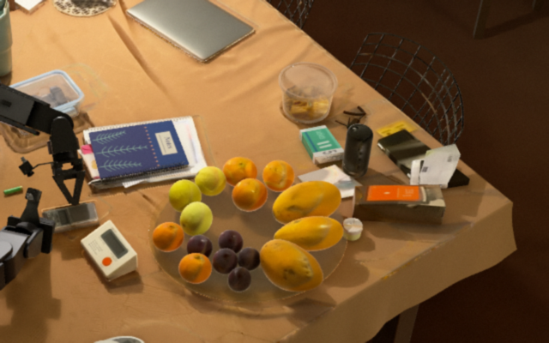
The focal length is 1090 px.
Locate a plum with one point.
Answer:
[241, 281]

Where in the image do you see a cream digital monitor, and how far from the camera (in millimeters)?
(104,255), 2386 millimeters

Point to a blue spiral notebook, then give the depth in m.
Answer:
(139, 154), 2.617 m

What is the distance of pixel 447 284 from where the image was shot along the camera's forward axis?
264.4 cm

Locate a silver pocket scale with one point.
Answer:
(64,218)

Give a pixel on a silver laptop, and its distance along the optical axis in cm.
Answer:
(184, 29), 301.7 cm

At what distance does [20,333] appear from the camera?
2.262 m

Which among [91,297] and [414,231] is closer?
[91,297]

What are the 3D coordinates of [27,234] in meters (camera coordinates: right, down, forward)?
(-0.517, 0.132, 2.275)

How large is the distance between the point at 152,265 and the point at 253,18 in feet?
3.140

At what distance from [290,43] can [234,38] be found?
0.156 m

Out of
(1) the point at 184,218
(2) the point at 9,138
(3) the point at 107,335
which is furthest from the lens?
(2) the point at 9,138

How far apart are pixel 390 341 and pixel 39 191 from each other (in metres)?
1.147

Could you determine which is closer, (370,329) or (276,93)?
(370,329)

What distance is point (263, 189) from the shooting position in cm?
251.4

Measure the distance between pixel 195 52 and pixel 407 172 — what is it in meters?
0.690

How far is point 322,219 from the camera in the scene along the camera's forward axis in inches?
95.73

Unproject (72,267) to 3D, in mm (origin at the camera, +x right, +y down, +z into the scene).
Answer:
(-445, 213, 2397)

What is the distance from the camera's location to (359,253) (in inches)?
97.70

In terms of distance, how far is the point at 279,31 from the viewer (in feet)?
10.032

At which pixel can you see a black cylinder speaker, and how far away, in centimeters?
[352,153], 259.8 centimeters

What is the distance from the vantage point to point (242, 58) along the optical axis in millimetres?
2959

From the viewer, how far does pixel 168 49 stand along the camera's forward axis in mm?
2968
